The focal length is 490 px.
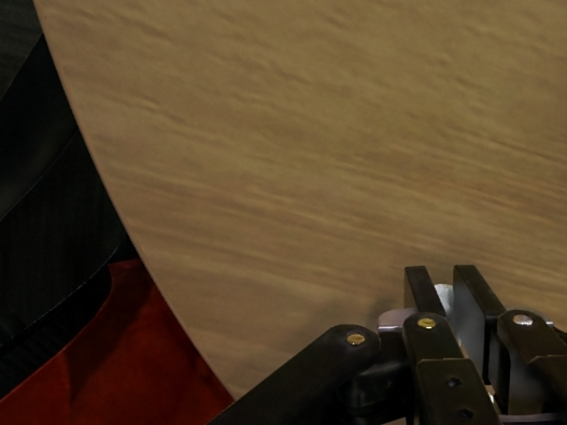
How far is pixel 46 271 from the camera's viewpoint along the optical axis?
3.662 ft

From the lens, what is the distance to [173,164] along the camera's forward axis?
184 mm

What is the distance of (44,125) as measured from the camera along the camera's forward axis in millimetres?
304

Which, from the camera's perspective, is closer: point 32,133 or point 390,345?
point 390,345

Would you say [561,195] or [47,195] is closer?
[561,195]

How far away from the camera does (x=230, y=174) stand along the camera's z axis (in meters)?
0.18

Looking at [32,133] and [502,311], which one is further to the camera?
[32,133]

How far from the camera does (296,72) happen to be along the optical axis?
0.17 m

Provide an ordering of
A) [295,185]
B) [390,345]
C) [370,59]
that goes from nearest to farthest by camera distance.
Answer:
[390,345] → [370,59] → [295,185]

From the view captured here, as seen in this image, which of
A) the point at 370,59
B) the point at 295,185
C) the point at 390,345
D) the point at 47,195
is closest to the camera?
the point at 390,345

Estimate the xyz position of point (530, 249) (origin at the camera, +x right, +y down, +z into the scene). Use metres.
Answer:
(0.097, 0.014, 0.182)

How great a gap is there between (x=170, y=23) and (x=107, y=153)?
5.2 centimetres

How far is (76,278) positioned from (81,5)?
103.8cm

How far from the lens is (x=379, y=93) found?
0.16 meters

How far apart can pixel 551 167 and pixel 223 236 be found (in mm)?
125

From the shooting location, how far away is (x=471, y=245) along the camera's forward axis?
18.4 cm

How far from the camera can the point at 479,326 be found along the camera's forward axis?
0.13m

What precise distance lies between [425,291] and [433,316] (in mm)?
22

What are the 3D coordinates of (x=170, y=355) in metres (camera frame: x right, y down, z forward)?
(-0.062, 0.081, 0.295)

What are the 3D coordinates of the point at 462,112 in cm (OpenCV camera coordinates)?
(6.2, -3.5, 16.3)

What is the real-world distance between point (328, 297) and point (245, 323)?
0.121 ft

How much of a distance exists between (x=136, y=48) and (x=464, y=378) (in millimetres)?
141

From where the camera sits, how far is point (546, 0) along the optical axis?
145 mm
